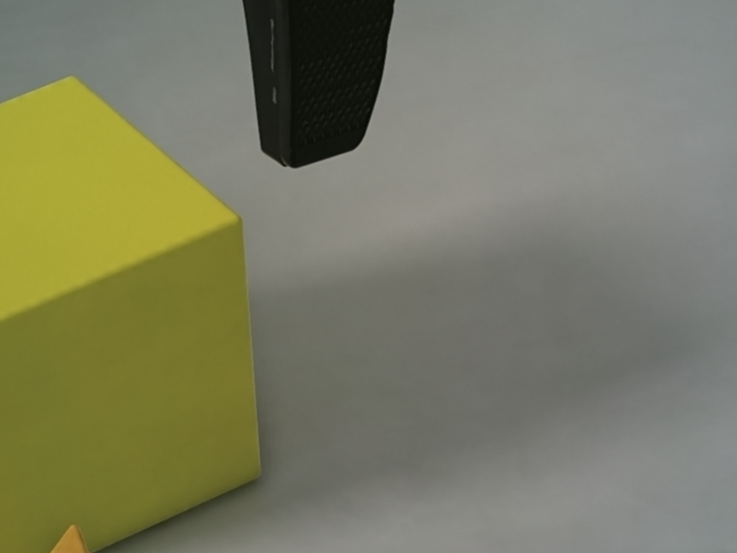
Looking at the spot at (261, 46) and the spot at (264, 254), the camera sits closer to the spot at (261, 46).
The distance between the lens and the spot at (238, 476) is 0.746 m.
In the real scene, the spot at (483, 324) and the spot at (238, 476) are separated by 0.068 m, point to point.
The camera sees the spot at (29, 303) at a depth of 0.696 m.
